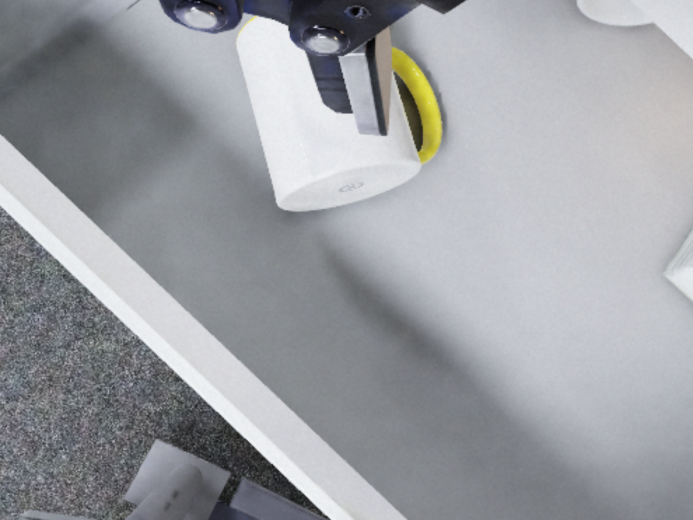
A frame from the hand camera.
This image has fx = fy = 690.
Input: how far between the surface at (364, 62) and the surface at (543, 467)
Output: Measured in 3D, the distance from the surface at (364, 62) to the surface at (543, 467) is 34.8 centimeters.
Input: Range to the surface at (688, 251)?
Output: In this image, the depth of the surface at (688, 251) is roughly 42.7 centimeters.
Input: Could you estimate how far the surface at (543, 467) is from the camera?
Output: The surface at (543, 467) lies at roughly 40.8 centimeters from the camera.
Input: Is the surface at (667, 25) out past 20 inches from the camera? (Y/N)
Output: N.
